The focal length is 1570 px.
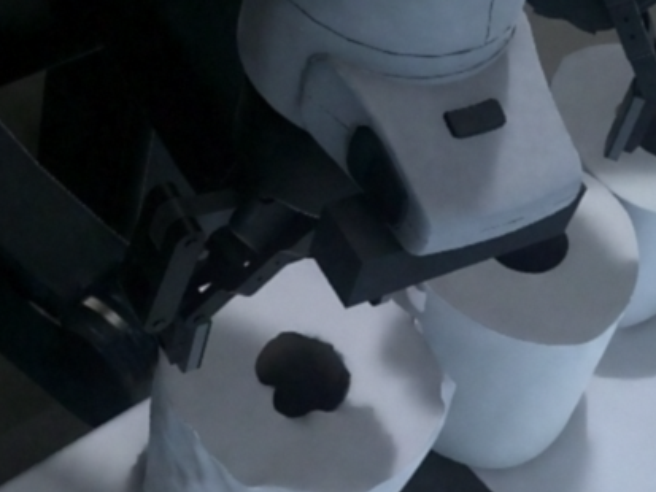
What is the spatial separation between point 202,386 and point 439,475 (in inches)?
6.88

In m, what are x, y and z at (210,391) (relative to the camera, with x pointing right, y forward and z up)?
(-0.052, 0.703, -0.065)

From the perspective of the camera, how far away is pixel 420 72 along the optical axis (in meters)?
0.486

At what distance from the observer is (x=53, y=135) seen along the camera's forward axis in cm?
178.1

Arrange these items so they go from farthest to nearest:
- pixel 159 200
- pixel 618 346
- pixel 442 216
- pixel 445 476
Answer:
pixel 618 346 > pixel 445 476 > pixel 159 200 > pixel 442 216

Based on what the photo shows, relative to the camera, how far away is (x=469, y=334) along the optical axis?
76.6 cm

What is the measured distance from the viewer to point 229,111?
1.207 m

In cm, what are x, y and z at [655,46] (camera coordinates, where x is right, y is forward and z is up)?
(15.6, 74.3, 9.5)

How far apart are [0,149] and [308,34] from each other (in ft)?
2.268

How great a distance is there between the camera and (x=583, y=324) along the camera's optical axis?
77.1cm

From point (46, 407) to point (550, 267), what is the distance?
3.082 ft

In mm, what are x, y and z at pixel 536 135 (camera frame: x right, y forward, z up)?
(66, 497, 35)

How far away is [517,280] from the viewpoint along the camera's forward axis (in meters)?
0.780

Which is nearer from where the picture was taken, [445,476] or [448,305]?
[448,305]

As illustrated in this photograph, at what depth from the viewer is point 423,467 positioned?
2.701 ft

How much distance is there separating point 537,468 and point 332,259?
14.60 inches

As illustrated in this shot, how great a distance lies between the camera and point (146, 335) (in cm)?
109.2

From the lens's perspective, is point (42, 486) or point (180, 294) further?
point (42, 486)

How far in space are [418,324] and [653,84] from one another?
0.160 m

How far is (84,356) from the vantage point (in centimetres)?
108.6

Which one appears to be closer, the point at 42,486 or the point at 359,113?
the point at 359,113

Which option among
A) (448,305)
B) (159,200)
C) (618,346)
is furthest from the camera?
(618,346)
